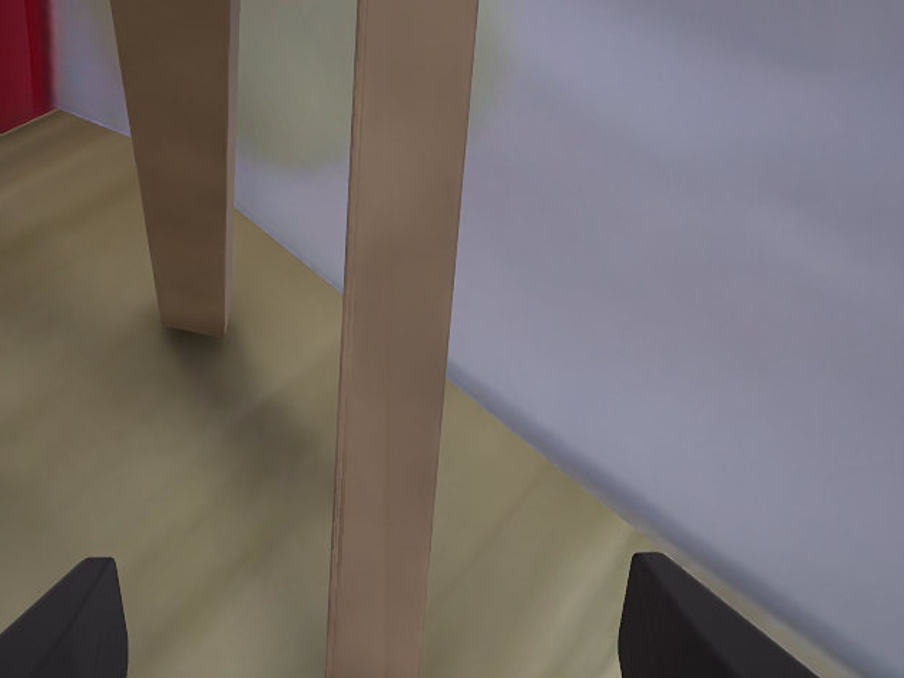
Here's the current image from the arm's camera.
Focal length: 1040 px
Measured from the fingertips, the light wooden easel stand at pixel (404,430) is 74 mm away.
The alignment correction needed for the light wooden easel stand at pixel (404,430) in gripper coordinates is 7 mm to the right and 28 mm down.
